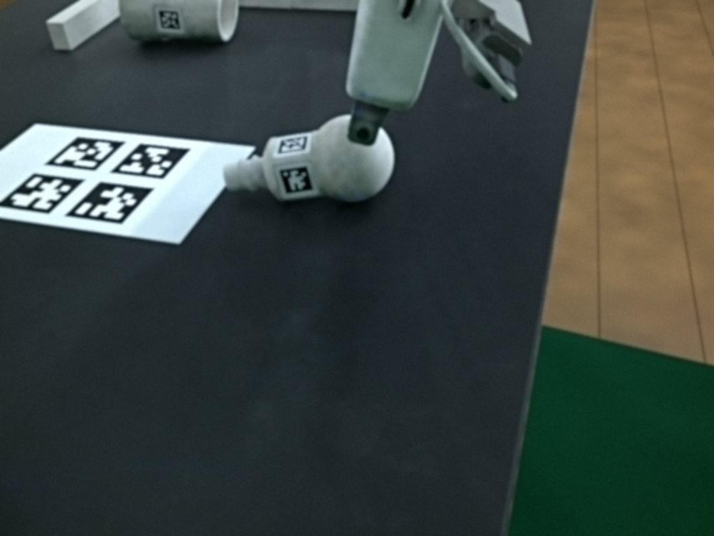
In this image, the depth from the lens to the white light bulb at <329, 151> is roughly 47.0 cm.
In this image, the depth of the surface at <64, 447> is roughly 35.3 cm.
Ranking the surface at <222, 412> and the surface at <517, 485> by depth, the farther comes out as the surface at <517, 485>.
